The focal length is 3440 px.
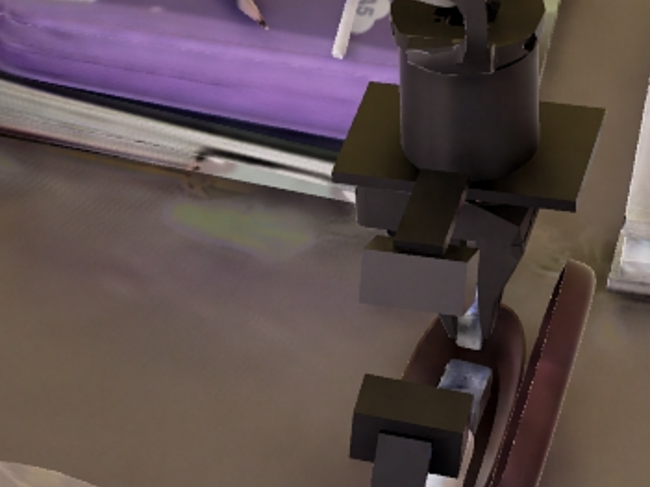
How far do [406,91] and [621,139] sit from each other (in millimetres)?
265

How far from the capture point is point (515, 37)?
136.7cm

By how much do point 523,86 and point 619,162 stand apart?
0.248m

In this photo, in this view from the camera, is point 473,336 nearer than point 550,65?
Yes

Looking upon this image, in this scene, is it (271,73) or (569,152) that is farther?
(271,73)

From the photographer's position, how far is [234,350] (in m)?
1.512

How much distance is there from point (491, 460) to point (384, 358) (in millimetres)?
94

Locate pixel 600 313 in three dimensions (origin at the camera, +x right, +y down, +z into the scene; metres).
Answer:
(0.124, 0.032, 1.544)

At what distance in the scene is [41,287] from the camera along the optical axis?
153.5 centimetres

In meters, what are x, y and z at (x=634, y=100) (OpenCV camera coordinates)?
(0.149, -0.069, 1.659)

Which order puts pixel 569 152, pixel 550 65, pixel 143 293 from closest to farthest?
pixel 569 152 < pixel 143 293 < pixel 550 65

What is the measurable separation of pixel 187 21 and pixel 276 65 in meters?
0.045

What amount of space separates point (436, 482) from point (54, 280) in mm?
217

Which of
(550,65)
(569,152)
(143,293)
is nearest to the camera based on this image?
(569,152)

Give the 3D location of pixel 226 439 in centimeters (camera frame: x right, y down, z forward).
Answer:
(-4.2, 8.4, 147.1)

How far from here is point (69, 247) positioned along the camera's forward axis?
1556mm

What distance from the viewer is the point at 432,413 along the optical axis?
4.220ft

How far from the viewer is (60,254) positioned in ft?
5.093

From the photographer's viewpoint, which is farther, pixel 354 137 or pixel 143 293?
pixel 143 293

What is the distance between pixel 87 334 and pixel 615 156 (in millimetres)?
279

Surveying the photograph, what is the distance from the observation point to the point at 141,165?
160.1 cm

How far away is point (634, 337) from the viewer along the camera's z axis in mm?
1534

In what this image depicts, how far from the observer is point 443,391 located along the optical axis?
1.296m
